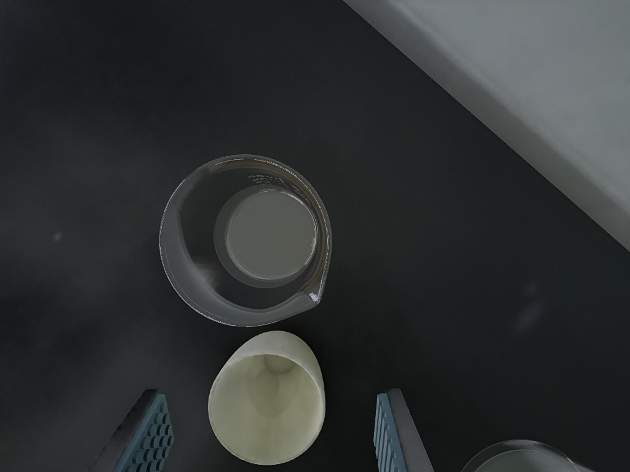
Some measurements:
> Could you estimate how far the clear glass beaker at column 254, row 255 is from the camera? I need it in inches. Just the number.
5.2
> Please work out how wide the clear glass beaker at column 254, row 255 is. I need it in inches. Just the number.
2.1
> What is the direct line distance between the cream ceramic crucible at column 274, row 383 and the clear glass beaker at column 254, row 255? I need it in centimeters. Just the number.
6.6
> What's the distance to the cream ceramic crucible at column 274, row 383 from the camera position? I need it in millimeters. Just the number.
152
